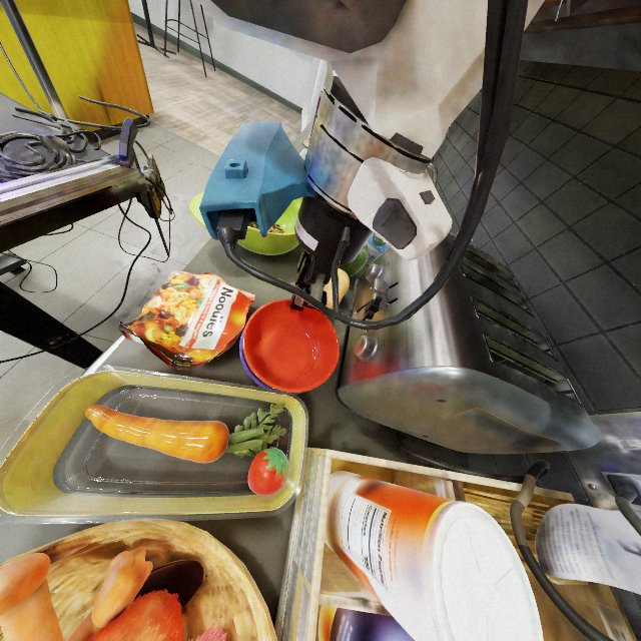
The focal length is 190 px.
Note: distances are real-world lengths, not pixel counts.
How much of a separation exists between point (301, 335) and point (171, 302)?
7.62 inches

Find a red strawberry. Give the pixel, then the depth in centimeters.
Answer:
(269,460), 21.7 centimeters

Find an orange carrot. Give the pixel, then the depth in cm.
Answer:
(208,437), 21.0 cm

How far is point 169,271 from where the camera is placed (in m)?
1.222

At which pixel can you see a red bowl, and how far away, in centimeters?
(308, 340), 33.5 centimeters

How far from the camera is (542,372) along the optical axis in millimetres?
234

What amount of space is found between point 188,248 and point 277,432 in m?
1.546

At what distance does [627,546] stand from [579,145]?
2.017 ft

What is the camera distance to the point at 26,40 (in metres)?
0.343

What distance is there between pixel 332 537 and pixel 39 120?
0.793 metres

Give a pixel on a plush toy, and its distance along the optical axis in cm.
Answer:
[110,604], 13.2 cm

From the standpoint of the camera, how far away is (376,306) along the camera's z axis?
111mm

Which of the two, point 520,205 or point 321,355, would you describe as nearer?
point 321,355

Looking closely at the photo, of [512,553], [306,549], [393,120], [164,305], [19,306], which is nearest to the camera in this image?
[393,120]

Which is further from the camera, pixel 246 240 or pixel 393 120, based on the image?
pixel 246 240

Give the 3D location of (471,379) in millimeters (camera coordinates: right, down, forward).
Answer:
(134, 52, 171)

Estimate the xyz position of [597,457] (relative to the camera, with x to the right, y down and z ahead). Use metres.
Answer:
(0.340, 0.168, 0.237)

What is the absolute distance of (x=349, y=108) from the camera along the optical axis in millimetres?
108

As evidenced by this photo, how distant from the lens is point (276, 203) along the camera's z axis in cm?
12.6

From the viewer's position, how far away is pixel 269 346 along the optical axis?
11.99 inches

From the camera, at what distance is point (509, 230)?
0.441m
